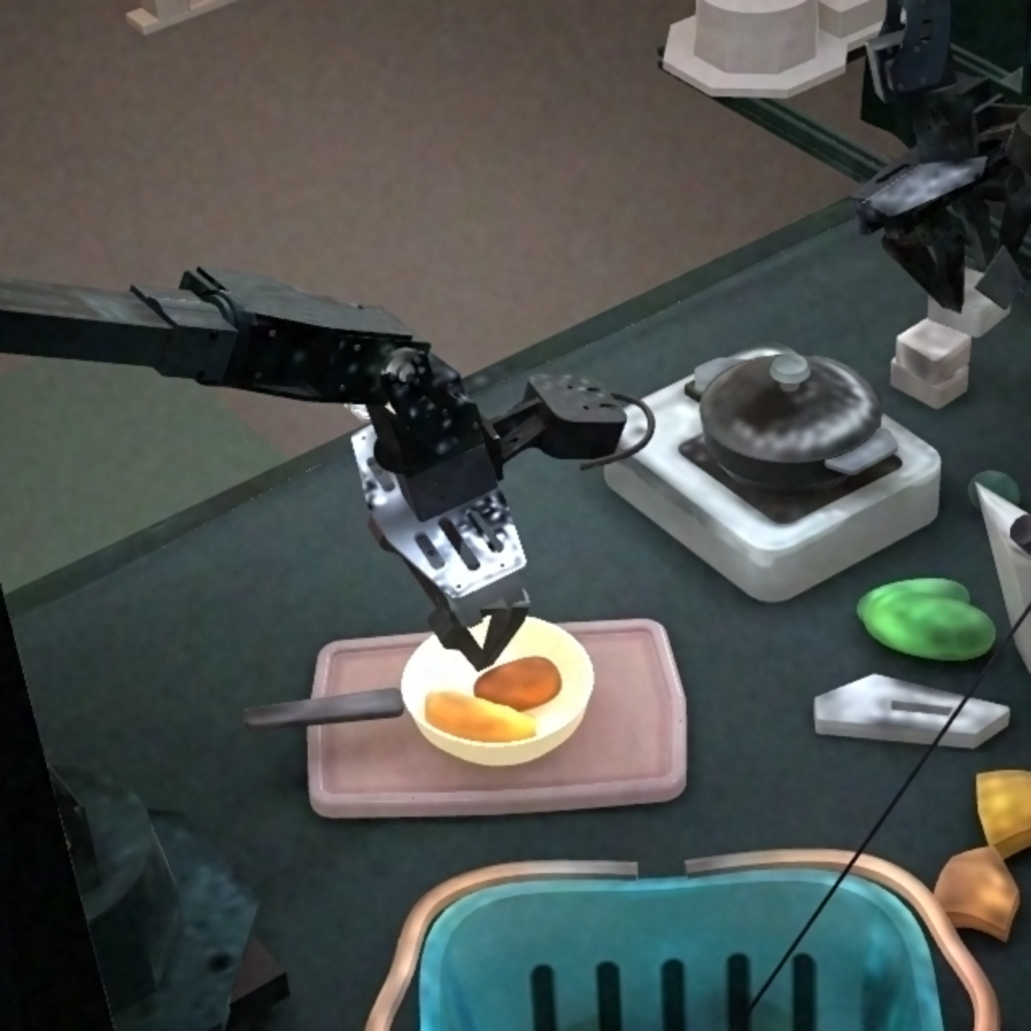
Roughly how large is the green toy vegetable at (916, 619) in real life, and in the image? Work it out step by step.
Physical size: about 7.9 cm
Edges: (860, 619), (990, 619)
Apparent size = 990 - 860 = 130 px
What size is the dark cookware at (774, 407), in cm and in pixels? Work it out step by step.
Physical size: about 11.3 cm
Edges: (702, 407), (879, 407)
Apparent size = 879 - 702 = 177 px
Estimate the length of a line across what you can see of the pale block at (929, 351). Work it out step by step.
Physical size: about 5.0 cm
Edges: (897, 338), (963, 365)
Apparent size = sqrt((963 - 897)^2 + (365 - 338)^2) = 71 px
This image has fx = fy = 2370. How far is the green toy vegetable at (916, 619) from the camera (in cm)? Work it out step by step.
Distance = focal length * physical size / apparent size = 2370 * 7.9 / 130 = 144.0 cm
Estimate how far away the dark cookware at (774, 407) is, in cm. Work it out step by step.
Distance = focal length * physical size / apparent size = 2370 * 11.3 / 177 = 151.3 cm
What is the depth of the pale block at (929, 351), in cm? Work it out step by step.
Distance = focal length * physical size / apparent size = 2370 * 5.0 / 71 = 166.9 cm
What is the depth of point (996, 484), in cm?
153.8
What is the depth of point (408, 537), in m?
1.261
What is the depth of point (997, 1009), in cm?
110.9
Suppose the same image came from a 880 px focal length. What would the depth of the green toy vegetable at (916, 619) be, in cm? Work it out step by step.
Distance = focal length * physical size / apparent size = 880 * 7.9 / 130 = 53.5 cm
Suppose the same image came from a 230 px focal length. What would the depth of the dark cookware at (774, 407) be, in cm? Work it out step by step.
Distance = focal length * physical size / apparent size = 230 * 11.3 / 177 = 14.7 cm
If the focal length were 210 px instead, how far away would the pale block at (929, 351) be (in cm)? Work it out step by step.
Distance = focal length * physical size / apparent size = 210 * 5.0 / 71 = 14.8 cm
